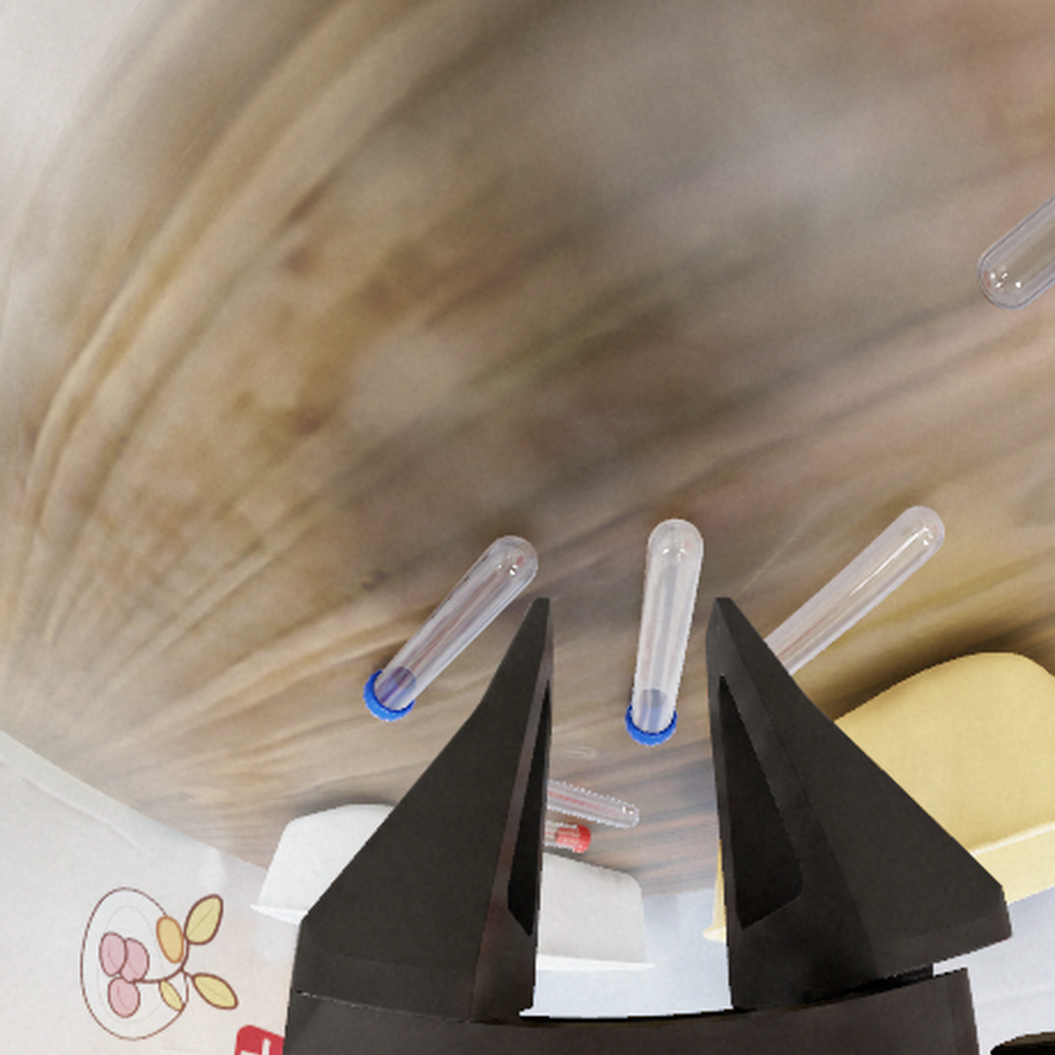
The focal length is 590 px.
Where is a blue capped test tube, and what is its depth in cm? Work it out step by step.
Location: (660, 672)
Edge pixels: (641, 623), (689, 629)
Span in the image = √((689 - 641)² + (629 - 623)²) = 48 px
Actual span ≈ 1.1 cm
Distance = focal length · actual span / span in the image = 590 · 1.1 / 48 = 13.5 cm
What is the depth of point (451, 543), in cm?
12.8
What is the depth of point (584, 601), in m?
0.141
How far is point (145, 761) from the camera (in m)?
0.274
